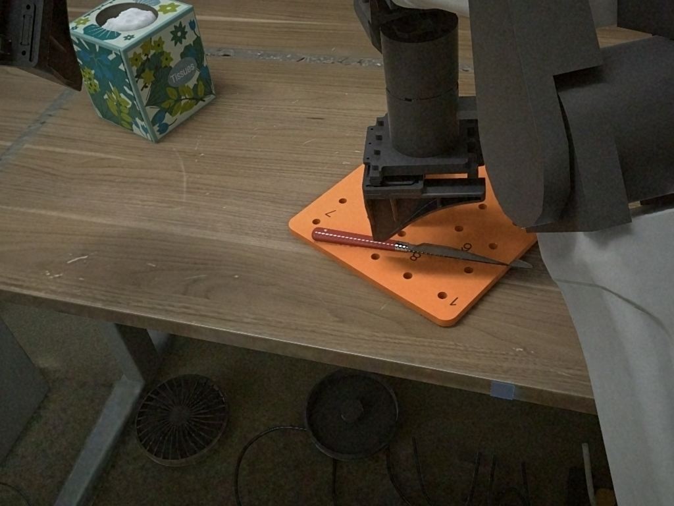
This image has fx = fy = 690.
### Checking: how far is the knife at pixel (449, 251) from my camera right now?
0.654 meters

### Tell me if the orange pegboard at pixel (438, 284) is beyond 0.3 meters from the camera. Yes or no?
Yes

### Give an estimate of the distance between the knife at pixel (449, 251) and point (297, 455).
0.946 meters

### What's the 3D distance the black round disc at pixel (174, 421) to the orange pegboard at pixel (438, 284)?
1.021 meters

